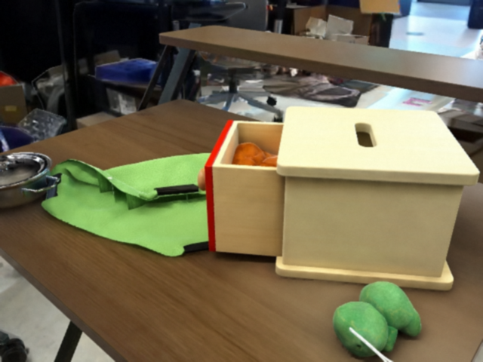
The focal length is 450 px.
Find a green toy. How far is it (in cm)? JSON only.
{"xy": [375, 323], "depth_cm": 30.8}
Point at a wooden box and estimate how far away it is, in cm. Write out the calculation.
Position in the image: (406, 201)
Edge pixels: (197, 180), (459, 202)
Apparent size = sqrt((459 - 197)^2 + (202 - 180)^2) = 263 px
Actual size: about 21.0 cm
Distance = focal length * actual size / apparent size = 450 * 21.0 / 263 = 35.9 cm
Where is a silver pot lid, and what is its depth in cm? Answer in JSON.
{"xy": [20, 165], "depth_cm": 53.2}
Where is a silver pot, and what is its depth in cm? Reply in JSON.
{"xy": [16, 198], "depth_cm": 50.1}
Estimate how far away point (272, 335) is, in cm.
33.7
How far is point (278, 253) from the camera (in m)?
0.406
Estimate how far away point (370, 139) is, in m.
0.462
